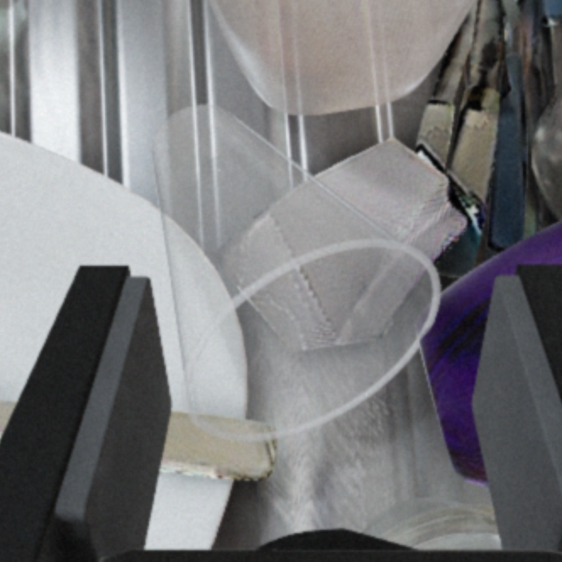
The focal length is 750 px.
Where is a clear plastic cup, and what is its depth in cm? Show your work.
Position in the image: (227, 198)
Edge pixels: (169, 280), (418, 249)
Apparent span = sqrt((418 - 169)**2 + (280 - 249)**2) = 251 px
Actual span ~ 6.7 cm
Distance from the camera = focal length * actual span / apparent span = 750 * 6.7 / 251 = 20.0 cm
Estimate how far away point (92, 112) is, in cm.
28.1
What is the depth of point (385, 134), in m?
0.279
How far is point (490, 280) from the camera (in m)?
0.217
